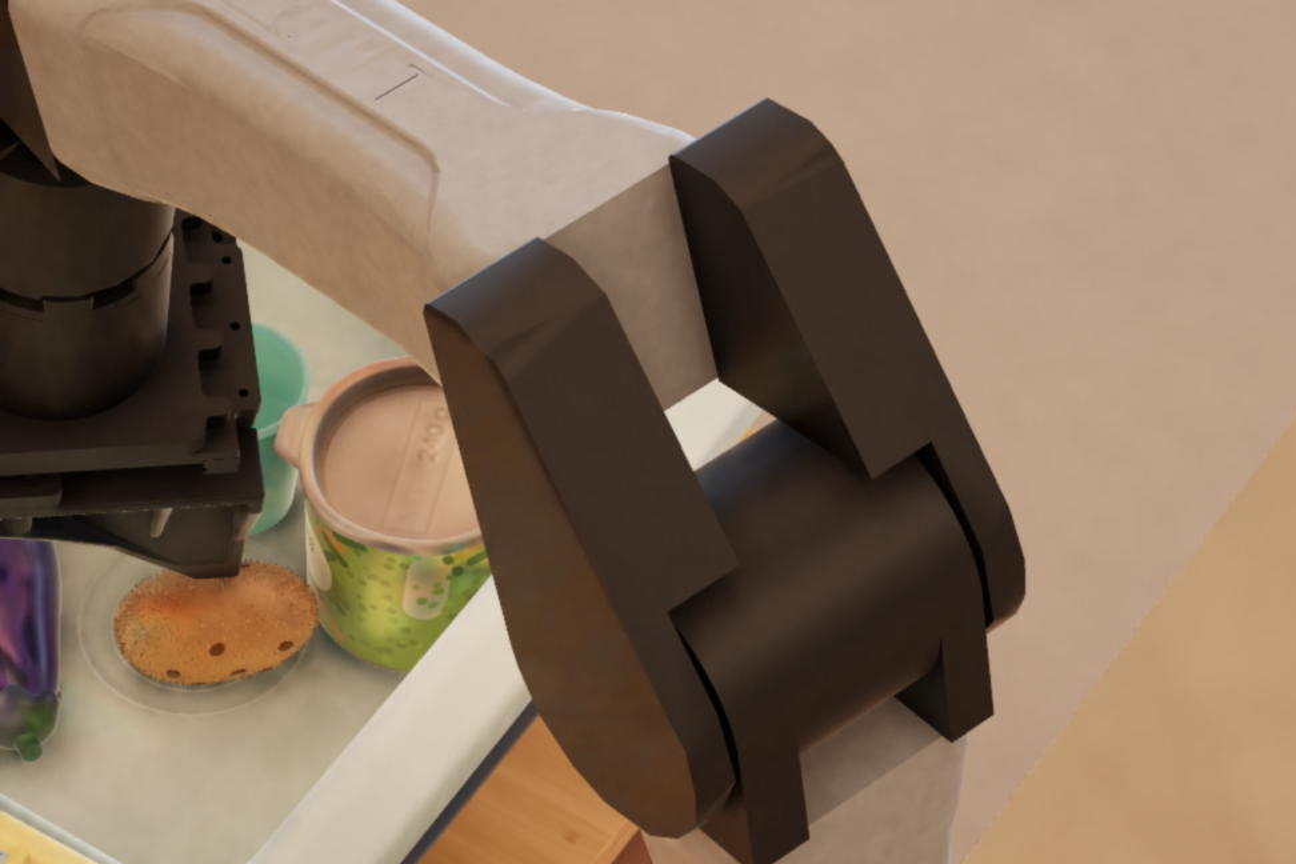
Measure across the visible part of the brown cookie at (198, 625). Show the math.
True span ≈ 5.5 cm
Endpoints: (116, 636), (317, 611)
Span in pixels = sqrt((317 - 116)^2 + (636 - 611)^2) = 203 px
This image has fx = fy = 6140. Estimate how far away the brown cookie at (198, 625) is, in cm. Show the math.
Depth = focal length * true span / span in pixels = 6140 * 5.5 / 203 = 166.4 cm
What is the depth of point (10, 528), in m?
1.553
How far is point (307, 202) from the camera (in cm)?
130.3
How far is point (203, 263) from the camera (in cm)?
155.3
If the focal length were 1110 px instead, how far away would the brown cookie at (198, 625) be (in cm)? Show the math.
Depth = focal length * true span / span in pixels = 1110 * 5.5 / 203 = 30.1 cm
